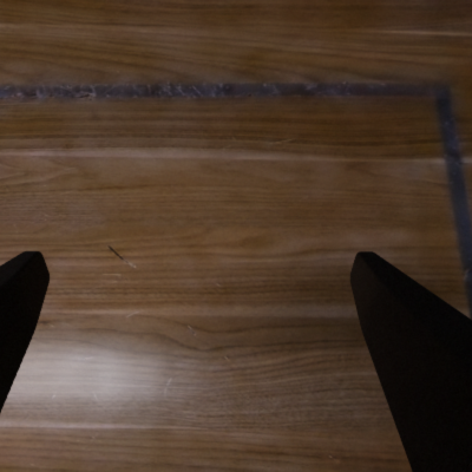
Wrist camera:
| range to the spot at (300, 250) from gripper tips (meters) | 0.304 |
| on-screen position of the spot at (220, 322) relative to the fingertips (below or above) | below |
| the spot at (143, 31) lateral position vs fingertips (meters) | left by 0.087 |
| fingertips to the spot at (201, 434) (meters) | 0.305 |
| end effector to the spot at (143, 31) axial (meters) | 0.440 |
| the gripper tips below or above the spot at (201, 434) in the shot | above |
